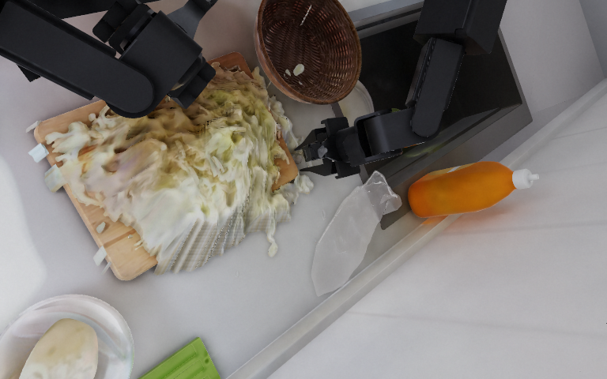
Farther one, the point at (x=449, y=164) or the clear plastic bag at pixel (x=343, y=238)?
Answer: the point at (x=449, y=164)
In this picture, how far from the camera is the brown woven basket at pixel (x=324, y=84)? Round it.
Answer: 0.94 m
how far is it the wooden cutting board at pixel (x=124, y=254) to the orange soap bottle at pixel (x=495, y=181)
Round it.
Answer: 0.67 m
